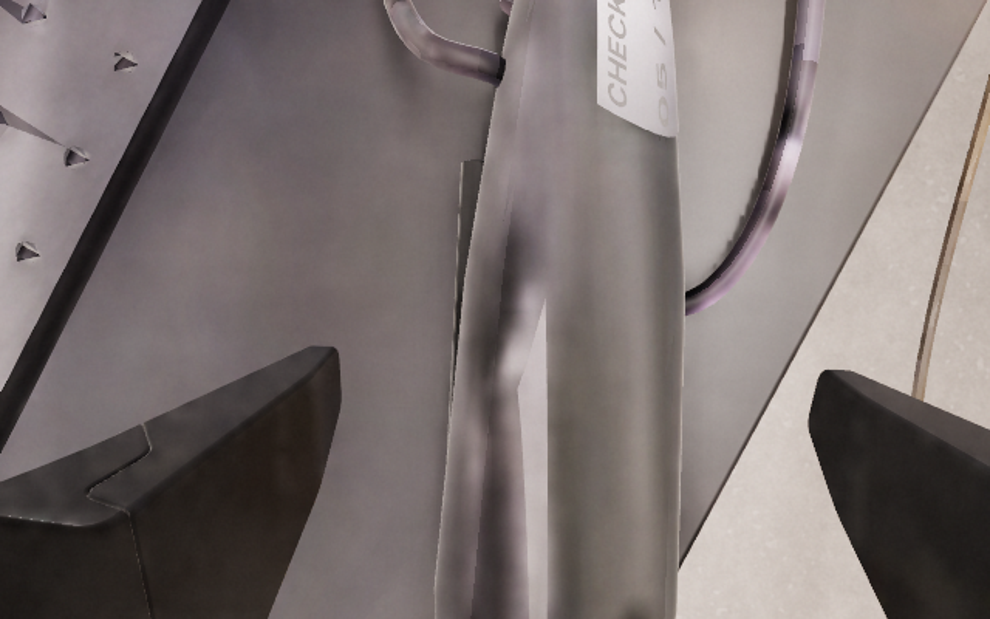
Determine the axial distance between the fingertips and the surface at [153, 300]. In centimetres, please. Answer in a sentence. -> The approach depth from the fingertips to the surface at [153, 300] is about 7 cm.
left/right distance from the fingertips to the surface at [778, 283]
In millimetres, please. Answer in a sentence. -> To be in line with the surface at [778, 283], the fingertips should slide 54 mm to the right.
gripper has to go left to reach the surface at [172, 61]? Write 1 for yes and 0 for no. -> 1
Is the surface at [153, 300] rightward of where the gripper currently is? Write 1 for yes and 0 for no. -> 0
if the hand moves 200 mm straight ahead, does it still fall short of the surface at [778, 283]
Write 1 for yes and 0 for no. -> 0
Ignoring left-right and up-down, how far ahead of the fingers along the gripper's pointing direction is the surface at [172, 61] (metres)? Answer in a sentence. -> The fingertips would draw level with the surface at [172, 61] after a forward move of 0.08 m.
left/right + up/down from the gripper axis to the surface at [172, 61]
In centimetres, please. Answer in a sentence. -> The alignment correction needed for the surface at [172, 61] in the tool frame is 9 cm to the left and 4 cm up.
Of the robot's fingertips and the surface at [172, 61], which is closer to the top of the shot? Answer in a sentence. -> The surface at [172, 61] is closer to the top edge than the robot's fingertips.
